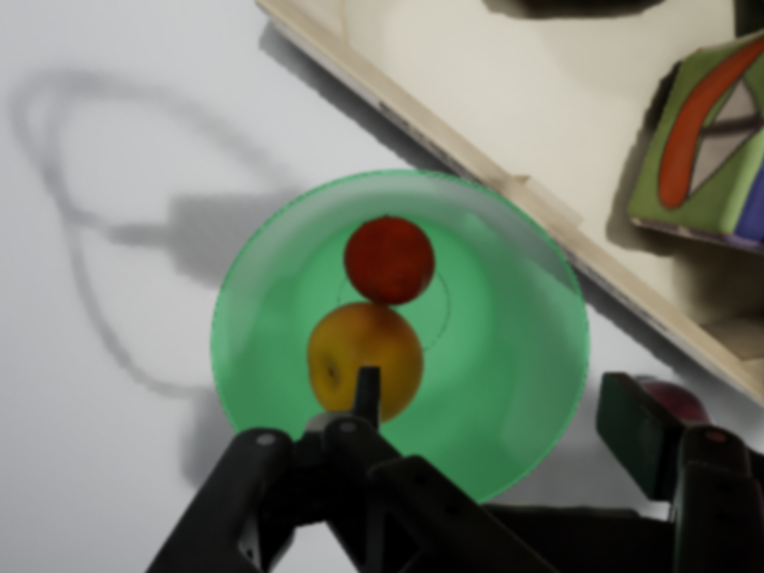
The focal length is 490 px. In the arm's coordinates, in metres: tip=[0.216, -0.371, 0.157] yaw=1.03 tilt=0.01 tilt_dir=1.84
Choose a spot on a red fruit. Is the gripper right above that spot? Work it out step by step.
Red fruit: pixel (402, 259)
Going straight down, the gripper lands at: (445, 299)
Offset right in the picture: about -0.027 m
Offset up in the picture: about 0.031 m
Picture right, in the arm's axes = (cos(yaw), sin(yaw)) = (cos(1.03), sin(1.03)) = (0.515, 0.857)
Picture up, in the arm's axes = (-sin(yaw), cos(yaw)) = (-0.857, 0.515)
Move = offset right * picture right + offset up * picture up = -0.027 * (0.515, 0.857) + 0.031 * (-0.857, 0.515) = (-0.040, -0.007) m
Goal = tip + move = (0.216, -0.371) + (-0.040, -0.007) = (0.176, -0.378) m
Length of the move = sqrt((-0.040)^2 + (-0.007)^2) = 0.041 m
Lined up (within 0.02 m)? 0.041 >= 0.02, so no
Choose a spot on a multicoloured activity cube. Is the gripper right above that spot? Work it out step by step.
Multicoloured activity cube: pixel (709, 143)
Going straight down, the gripper lands at: (445, 299)
Offset right in the picture: about 0.093 m
Offset up in the picture: about 0.082 m
Picture right, in the arm's axes = (cos(yaw), sin(yaw)) = (cos(1.03), sin(1.03)) = (0.515, 0.857)
Picture up, in the arm's axes = (-sin(yaw), cos(yaw)) = (-0.857, 0.515)
Move = offset right * picture right + offset up * picture up = 0.093 * (0.515, 0.857) + 0.082 * (-0.857, 0.515) = (-0.022, 0.122) m
Goal = tip + move = (0.216, -0.371) + (-0.022, 0.122) = (0.194, -0.249) m
Length of the move = sqrt((-0.022)^2 + 0.122^2) = 0.124 m
Lined up (within 0.02 m)? 0.124 >= 0.02, so no
